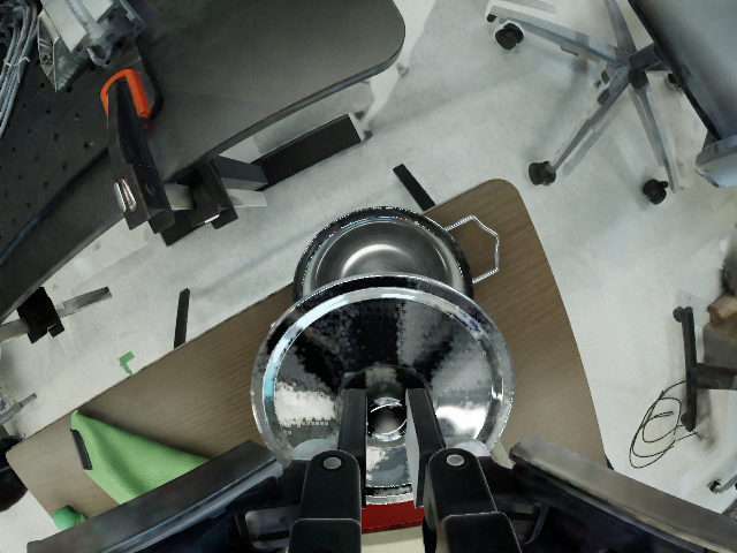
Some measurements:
Need to know the nearer one: point (x=42, y=225) or point (x=29, y=350). Reply in plain English.
Going with point (x=42, y=225).
Depth comparison between point (x=171, y=191) and the grey office chair at (x=708, y=63): which is farther? Reply in plain English.
The grey office chair at (x=708, y=63), it's more distant.
How long would a straight line from point (x=42, y=225) to the grey office chair at (x=708, y=63) be? In centimeters, please. Reply in plain English.
My estimate is 87.1 cm.
How far is point (x=720, y=243) from point (x=605, y=206)? In centimeters, please. Reply in plain English.
About 59.6 cm apart.
Not the pixel distance, the real one: how far is point (x=171, y=191) from point (x=58, y=290)? In centimeters, please. Reply in plain English.
That's roughly 120.0 cm.
38 cm: is point (x=720, y=243) farther than that from the camera?
Yes
At what distance from the camera does point (x=58, y=290) appear? In centimeters, please. Reply in plain English.
96.8 cm from the camera.
how far away is point (x=603, y=175) from the camera in this shot
In centimeters, please. Reply in plain English.
Point (x=603, y=175) sits about 89.9 cm away.
